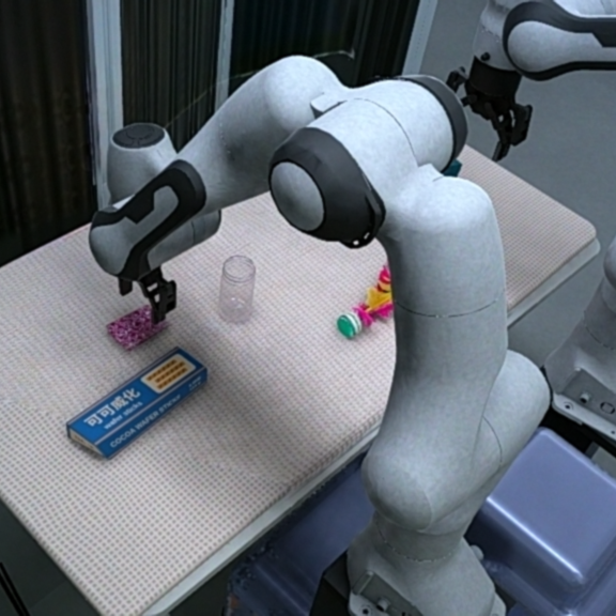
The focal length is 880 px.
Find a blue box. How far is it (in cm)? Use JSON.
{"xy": [117, 412], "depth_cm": 129.8}
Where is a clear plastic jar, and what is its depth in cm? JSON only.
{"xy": [243, 291], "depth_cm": 143.1}
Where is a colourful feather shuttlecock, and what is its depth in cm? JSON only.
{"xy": [351, 327], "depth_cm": 146.8}
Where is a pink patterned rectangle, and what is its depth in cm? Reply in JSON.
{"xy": [137, 329], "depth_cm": 144.8}
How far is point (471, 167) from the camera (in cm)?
184.3
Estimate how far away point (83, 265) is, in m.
1.539
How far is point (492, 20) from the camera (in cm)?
121.0
